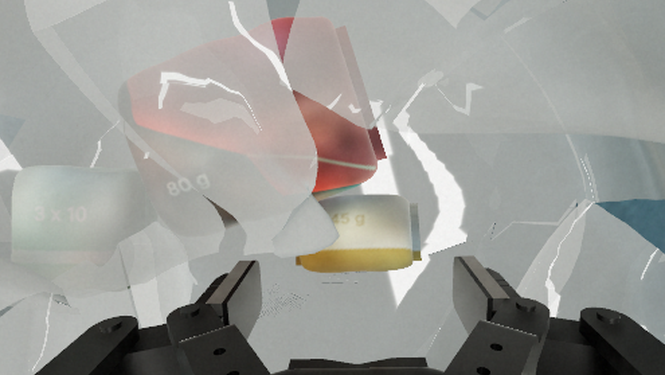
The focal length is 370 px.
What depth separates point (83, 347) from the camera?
3.63 inches

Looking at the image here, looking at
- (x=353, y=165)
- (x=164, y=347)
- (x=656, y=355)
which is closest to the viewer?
(x=656, y=355)

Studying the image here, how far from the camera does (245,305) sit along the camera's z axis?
0.13m

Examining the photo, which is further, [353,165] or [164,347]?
[353,165]

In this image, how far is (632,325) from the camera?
0.09m

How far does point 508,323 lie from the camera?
93 millimetres

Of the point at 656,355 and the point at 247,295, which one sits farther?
the point at 247,295

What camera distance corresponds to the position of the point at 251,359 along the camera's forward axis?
76mm

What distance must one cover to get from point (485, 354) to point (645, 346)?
40 mm

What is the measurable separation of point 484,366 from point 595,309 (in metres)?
0.05

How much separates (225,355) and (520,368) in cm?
5.8

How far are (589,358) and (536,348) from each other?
2.2 centimetres

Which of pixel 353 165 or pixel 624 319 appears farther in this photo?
pixel 353 165

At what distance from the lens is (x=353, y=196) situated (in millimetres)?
170

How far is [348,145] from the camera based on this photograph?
15.4 cm

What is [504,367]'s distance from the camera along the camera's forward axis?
0.07m

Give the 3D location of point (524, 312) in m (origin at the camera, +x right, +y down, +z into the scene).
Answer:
(0.051, 0.033, 0.097)

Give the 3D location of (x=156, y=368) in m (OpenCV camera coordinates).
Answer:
(-0.046, 0.047, 0.100)

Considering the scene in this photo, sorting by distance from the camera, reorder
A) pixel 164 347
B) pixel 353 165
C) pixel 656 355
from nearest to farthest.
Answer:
pixel 656 355, pixel 164 347, pixel 353 165

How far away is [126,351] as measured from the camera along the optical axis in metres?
0.10

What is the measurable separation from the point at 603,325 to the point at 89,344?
126 millimetres

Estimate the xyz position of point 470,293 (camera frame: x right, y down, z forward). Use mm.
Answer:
(47, 36, 124)

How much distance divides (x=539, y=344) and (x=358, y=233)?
85mm
